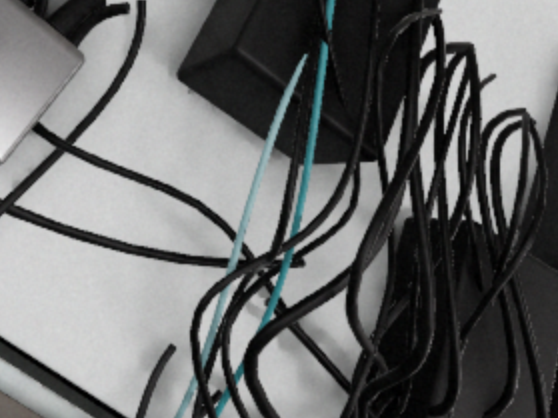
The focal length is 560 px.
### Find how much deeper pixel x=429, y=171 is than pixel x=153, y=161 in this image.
108 millimeters.

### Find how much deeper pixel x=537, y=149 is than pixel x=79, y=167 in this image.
66 millimeters.

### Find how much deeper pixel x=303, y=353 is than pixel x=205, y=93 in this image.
52 millimeters.

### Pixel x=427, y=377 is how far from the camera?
301 millimeters.

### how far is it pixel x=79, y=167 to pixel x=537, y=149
229 millimeters.

